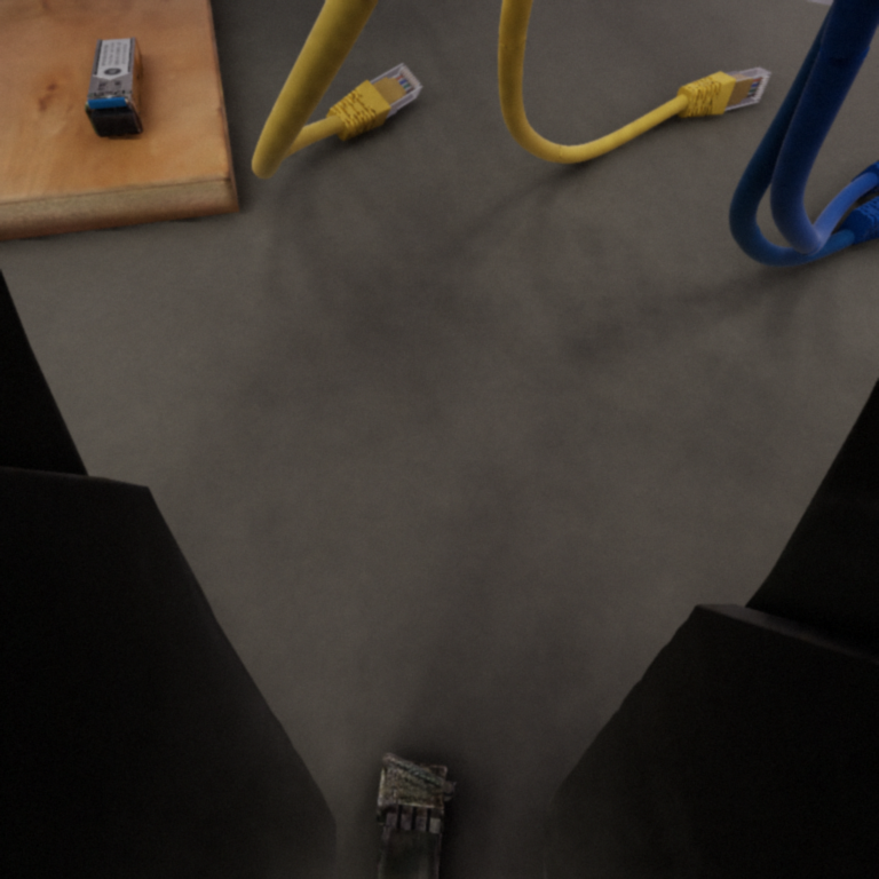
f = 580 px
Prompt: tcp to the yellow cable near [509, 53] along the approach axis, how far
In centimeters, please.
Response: For the fingertips to be even with the yellow cable near [509, 53], the arm must advance 3.8 cm.

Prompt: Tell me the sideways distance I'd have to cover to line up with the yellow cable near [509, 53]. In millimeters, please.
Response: The arm's lateral step to align the jaws with the yellow cable near [509, 53] is 14 mm to the right.

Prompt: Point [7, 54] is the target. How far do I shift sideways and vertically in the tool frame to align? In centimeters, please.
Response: To line the gripper up with point [7, 54] in its own frame, it should move 16.8 cm to the left and 20.2 cm up.

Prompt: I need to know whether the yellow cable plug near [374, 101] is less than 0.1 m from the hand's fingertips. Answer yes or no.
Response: No

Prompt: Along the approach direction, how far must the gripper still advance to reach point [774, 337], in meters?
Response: The approach depth from the fingertips to point [774, 337] is about 0.086 m.

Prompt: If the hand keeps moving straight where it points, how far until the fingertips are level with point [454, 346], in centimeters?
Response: To be level with point [454, 346], the gripper must still advance 7.9 cm.

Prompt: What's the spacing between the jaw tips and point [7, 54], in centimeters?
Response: Distance from the claw tips to point [7, 54] is estimated at 29.7 cm.

